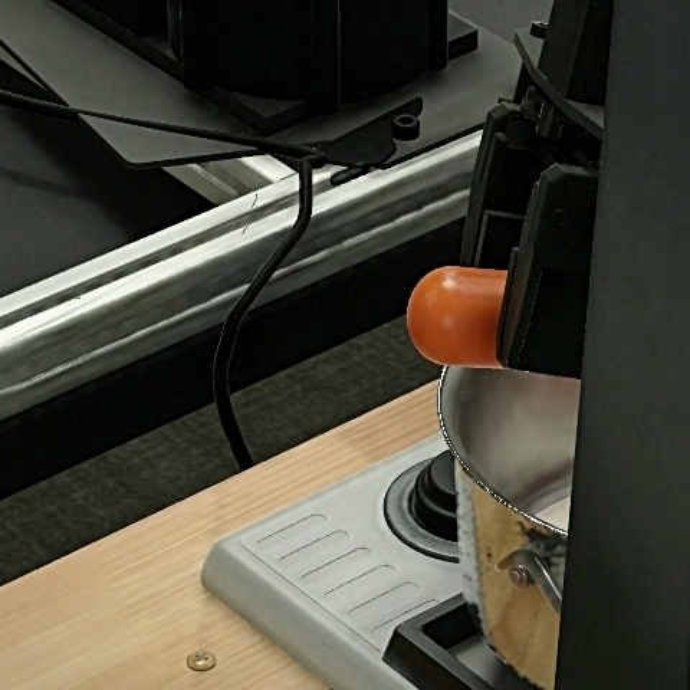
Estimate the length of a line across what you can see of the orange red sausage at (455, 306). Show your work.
True size ≈ 2.4 cm
Edge pixels: (453, 366), (458, 266)
Apparent size = √((458 − 453)² + (366 − 266)²) = 100 px
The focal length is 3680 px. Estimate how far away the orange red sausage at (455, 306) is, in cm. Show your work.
Depth = focal length × true size / apparent size = 3680 × 2.4 / 100 = 88.3 cm
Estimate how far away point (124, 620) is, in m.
0.989
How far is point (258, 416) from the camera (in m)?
2.106
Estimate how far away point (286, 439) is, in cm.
208.8
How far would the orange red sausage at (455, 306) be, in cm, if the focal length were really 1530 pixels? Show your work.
Depth = focal length × true size / apparent size = 1530 × 2.4 / 100 = 36.7 cm
